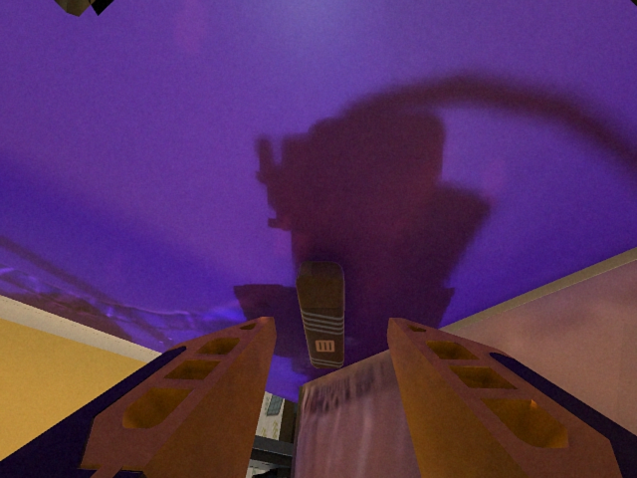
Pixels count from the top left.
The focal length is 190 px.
Depth estimate for the dark striped bar at (x=317, y=281), please. Measure in cm. Roughly is fine.
Answer:
8
What's the range from the camera to pixel (x=611, y=368) in cm? Roughly is fine.
Answer:
7
Of the two, pixel (x=321, y=327) and pixel (x=301, y=467), which one is farther back?
Answer:
pixel (x=301, y=467)
What distance is pixel (x=221, y=459) from the camera at in cm? Roughly is fine.
Answer:
5
I want to know how far pixel (x=636, y=287) is from the camera. Measure in cm. Roughly is fine.
Answer:
7
I want to know how far pixel (x=611, y=368) is from the dark striped bar at (x=317, y=281). Measure in cm. Roughly is fine.
Answer:
10
What distance is pixel (x=334, y=421) from the camera at in cm? Roughly is fine.
Answer:
13
Length of the straight line joining pixel (x=334, y=421) and pixel (x=321, y=327) in cm? Roughly is fine.
Answer:
8
